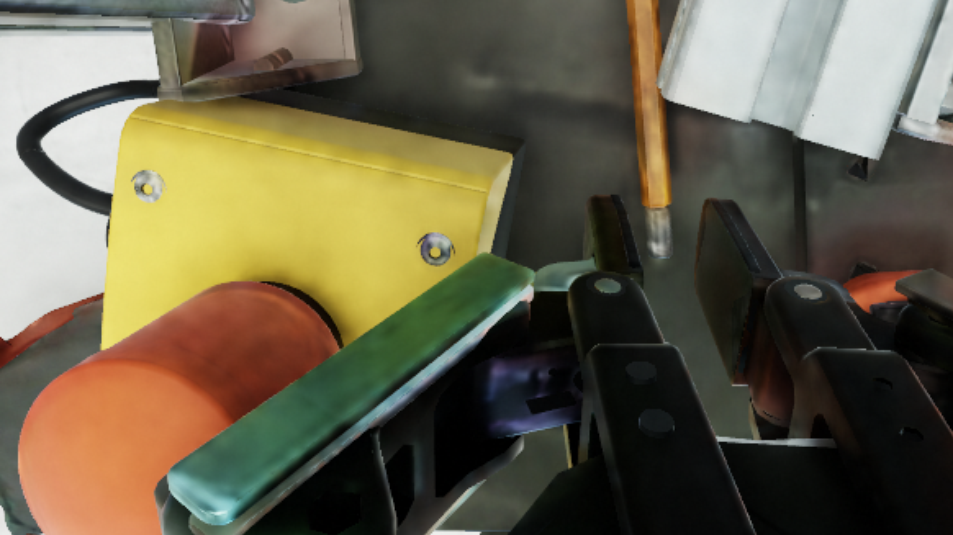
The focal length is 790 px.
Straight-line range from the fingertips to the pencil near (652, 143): 2.6 cm.
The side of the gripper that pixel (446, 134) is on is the left.
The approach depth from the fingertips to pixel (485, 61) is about 3.6 cm.
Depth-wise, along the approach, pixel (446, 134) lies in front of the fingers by 1.5 cm.
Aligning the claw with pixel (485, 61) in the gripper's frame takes 3.9 cm left and 3.1 cm up.
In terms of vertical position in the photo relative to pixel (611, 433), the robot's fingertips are further up.
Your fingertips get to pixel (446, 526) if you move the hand 5.1 cm left, 9.6 cm down and 1.4 cm forward.
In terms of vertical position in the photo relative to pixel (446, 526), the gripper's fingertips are further up.
